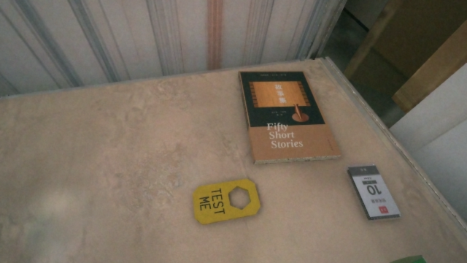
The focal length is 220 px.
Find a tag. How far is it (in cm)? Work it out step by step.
Location: (214, 204)
Edge pixels: (194, 207), (257, 195)
Span in pixels = √((257 - 194)² + (207 - 195)²) = 64 px
Real span ≈ 8.7 cm
Distance from the camera = focal length · real span / span in pixels = 220 · 8.7 / 64 = 29.9 cm
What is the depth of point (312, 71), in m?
0.473
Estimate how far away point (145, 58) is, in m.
0.454
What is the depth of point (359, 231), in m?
0.289
